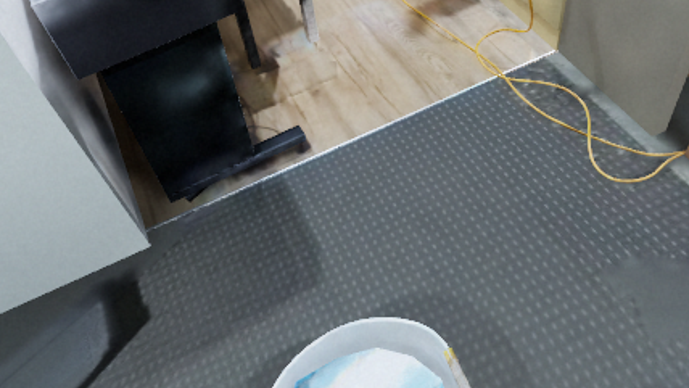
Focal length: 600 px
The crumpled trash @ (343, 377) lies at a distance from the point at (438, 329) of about 0.4 meters.
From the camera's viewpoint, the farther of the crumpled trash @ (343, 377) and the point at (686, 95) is the point at (686, 95).
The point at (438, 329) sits 1.5 meters from the camera.
